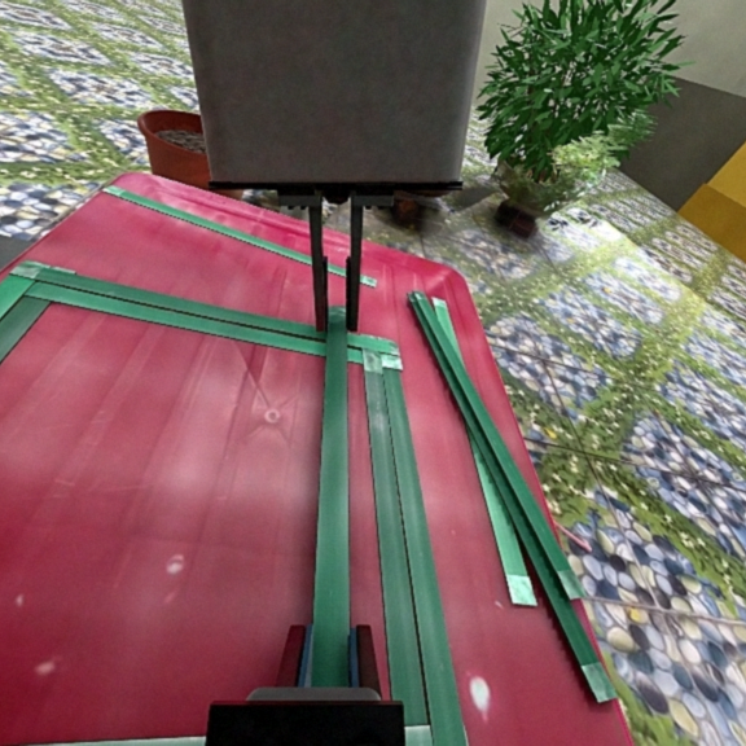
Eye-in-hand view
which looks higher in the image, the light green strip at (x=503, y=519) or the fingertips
the light green strip at (x=503, y=519)
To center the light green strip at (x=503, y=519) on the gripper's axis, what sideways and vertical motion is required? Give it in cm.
right: 10.5; up: 2.3
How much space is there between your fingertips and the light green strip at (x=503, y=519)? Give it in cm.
13.9
